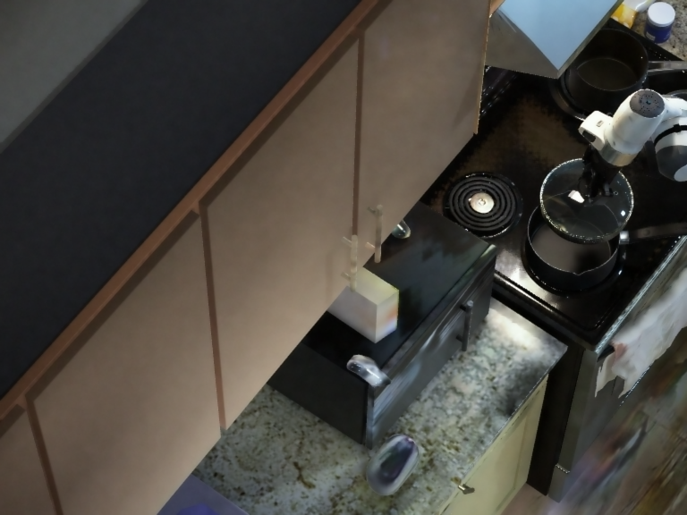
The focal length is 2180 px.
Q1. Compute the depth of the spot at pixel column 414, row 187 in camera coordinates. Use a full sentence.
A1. The spot at pixel column 414, row 187 appears at a camera distance of 4.3 m.

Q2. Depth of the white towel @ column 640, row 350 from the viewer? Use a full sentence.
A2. From the lens, the white towel @ column 640, row 350 is about 4.9 m away.

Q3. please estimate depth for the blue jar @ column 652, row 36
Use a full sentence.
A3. The camera's distance to the blue jar @ column 652, row 36 comes out to 5.2 m.

